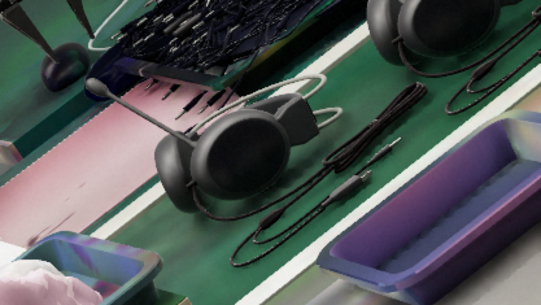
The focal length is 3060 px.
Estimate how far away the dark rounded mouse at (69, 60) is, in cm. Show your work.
Physical size ≈ 6.4 cm
Endpoints: (41, 80), (86, 50)
Size in the image = sqrt((86 - 41)^2 + (80 - 50)^2) = 54 px
Depth = focal length * physical size / size in the image = 3060 * 6.4 / 54 = 362.7 cm
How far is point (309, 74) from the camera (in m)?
2.957
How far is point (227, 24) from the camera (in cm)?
325.2
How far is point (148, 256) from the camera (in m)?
2.590
